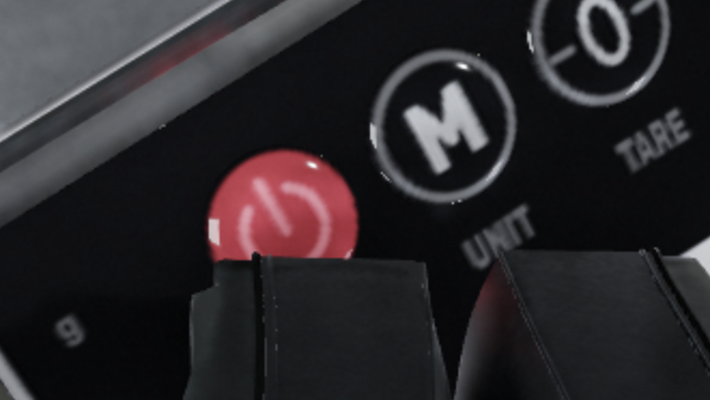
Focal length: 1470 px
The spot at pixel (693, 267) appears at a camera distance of 3.6 inches.
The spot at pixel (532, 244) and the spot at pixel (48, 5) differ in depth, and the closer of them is the spot at pixel (48, 5).
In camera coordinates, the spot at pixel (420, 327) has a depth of 3.3 inches.
